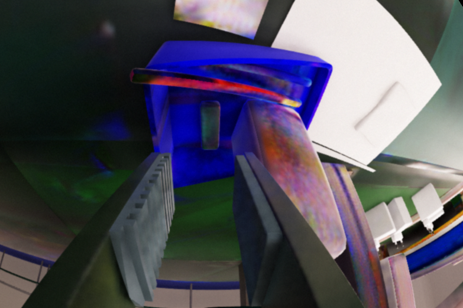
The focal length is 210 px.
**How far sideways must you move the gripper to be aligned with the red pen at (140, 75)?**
2.9 cm to the left.

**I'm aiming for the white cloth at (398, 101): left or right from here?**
Right.

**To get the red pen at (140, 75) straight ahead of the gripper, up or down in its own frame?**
Up.

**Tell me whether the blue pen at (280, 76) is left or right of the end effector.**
Right.

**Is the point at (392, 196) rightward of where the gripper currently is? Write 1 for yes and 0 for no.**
1

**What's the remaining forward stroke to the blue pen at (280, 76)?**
Around 8.1 cm.

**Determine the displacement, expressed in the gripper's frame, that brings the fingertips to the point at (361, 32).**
12.0 cm to the right, 9.3 cm up, 6.8 cm forward.

